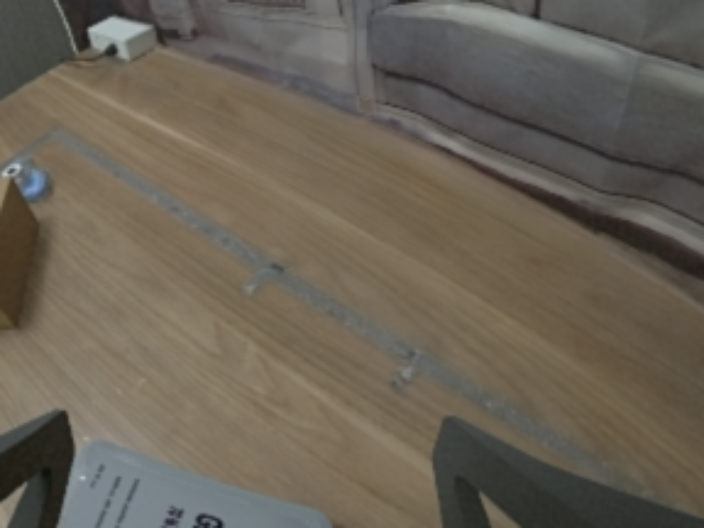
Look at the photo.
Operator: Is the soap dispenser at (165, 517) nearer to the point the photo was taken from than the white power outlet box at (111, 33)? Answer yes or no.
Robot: Yes
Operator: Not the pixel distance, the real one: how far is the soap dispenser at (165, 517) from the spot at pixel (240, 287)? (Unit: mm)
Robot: 247
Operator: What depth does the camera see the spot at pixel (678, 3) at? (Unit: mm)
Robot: 307
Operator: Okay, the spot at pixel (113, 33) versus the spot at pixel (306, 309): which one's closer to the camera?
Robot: spot at pixel (306, 309)
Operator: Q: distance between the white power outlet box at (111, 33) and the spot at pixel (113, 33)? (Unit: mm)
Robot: 6
